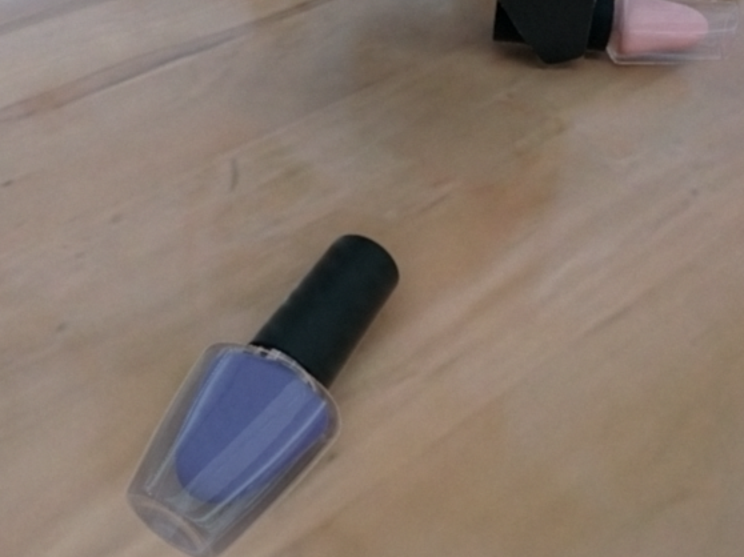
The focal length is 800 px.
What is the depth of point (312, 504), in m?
0.128
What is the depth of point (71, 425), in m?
0.141
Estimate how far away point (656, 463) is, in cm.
13.1
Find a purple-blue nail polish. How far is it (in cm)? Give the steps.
Position in the image: (246, 432)
Edge pixels: (152, 532), (297, 363)
Apparent span = sqrt((297 - 152)^2 + (532 - 363)^2) = 223 px
True span: about 3.3 cm
Distance = focal length * true span / apparent span = 800 * 3.3 / 223 = 11.8 cm
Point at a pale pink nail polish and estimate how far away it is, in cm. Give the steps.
Position in the image: (675, 20)
Edge pixels: (613, 22), (735, 38)
Apparent span = sqrt((735 - 613)^2 + (38 - 22)^2) = 123 px
True span: about 3.1 cm
Distance = focal length * true span / apparent span = 800 * 3.1 / 123 = 20.2 cm
